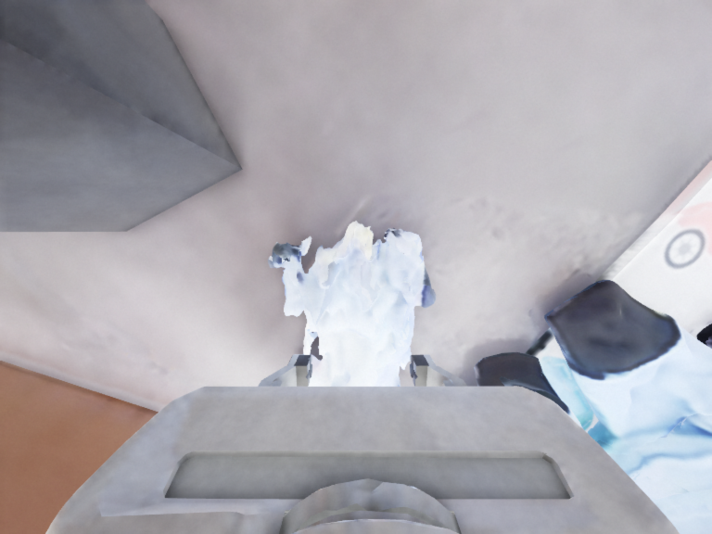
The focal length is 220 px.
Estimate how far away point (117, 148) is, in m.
0.126
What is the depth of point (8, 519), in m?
0.155
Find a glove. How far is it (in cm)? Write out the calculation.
Position in the image: (625, 363)
Edge pixels: (577, 384), (687, 332)
Span in pixels = sqrt((687 - 577)^2 + (384 - 332)^2) = 122 px
True span ≈ 11.3 cm
Depth = focal length * true span / span in pixels = 220 * 11.3 / 122 = 20.4 cm
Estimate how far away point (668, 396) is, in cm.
19.4
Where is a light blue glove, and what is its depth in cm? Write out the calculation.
Position in the image: (370, 326)
Edge pixels: (307, 322), (431, 288)
Span in pixels = sqrt((431 - 307)^2 + (322 - 288)^2) = 129 px
True span ≈ 11.8 cm
Depth = focal length * true span / span in pixels = 220 * 11.8 / 129 = 20.1 cm
